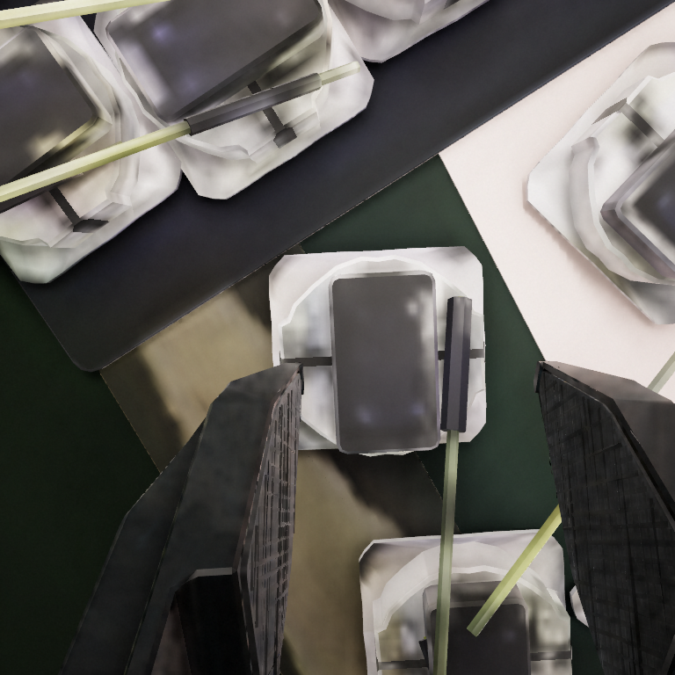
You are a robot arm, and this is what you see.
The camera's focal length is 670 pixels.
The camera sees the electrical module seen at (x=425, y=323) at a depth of 13.9 centimeters.
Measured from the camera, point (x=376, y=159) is 15.7 centimeters away.
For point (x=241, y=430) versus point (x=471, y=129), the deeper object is point (x=471, y=129).
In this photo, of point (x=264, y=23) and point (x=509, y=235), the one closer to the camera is point (x=264, y=23).
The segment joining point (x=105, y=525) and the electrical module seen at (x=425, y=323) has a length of 10.2 centimeters.
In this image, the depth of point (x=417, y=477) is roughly 17.0 centimeters.
